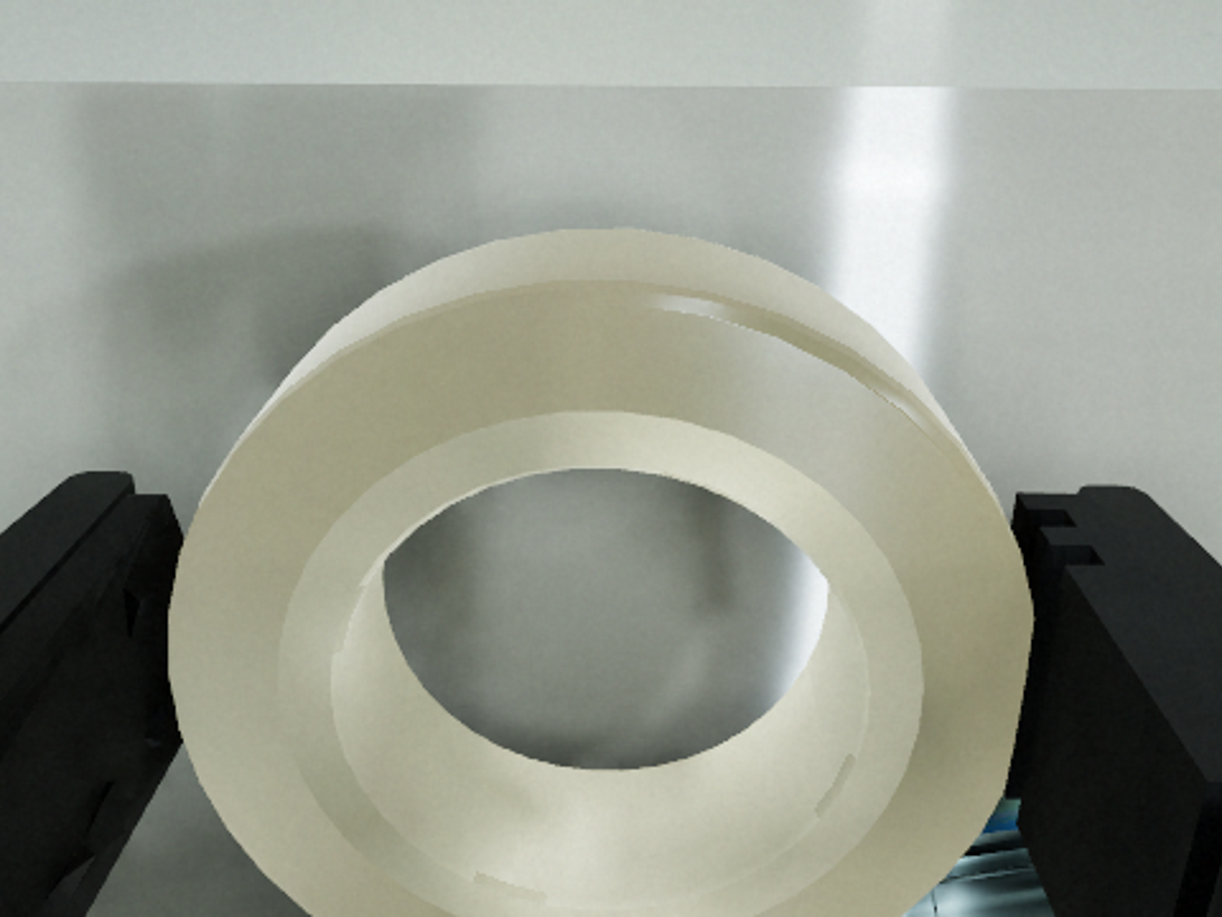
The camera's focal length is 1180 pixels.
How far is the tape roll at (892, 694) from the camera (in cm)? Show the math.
Actual size: about 4.3 cm
Opposite edges: (175, 573), (1025, 573)
Apparent size = 1025 - 175 = 850 px
Distance = focal length * actual size / apparent size = 1180 * 4.3 / 850 = 6.0 cm
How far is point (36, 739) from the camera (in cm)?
5.1
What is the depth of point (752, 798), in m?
0.073
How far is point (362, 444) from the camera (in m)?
0.058
